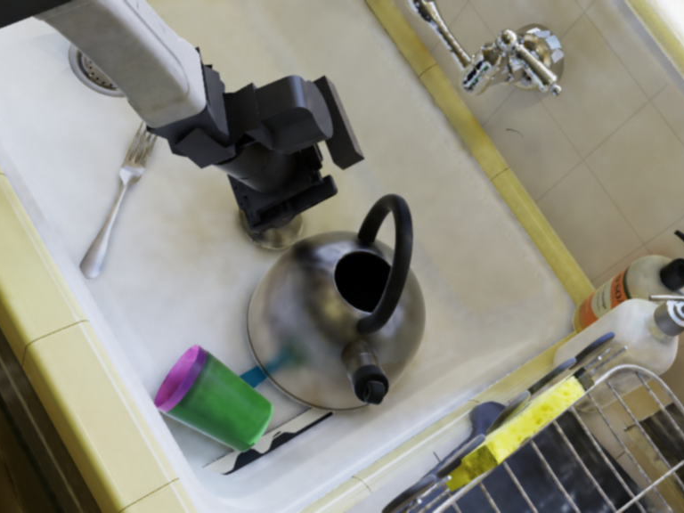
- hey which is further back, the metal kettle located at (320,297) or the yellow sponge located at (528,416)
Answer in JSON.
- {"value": "metal kettle"}
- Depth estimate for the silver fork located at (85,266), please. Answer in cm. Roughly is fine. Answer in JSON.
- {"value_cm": 98}
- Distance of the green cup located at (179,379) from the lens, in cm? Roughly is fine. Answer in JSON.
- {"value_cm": 95}
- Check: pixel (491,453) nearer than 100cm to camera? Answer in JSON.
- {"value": true}
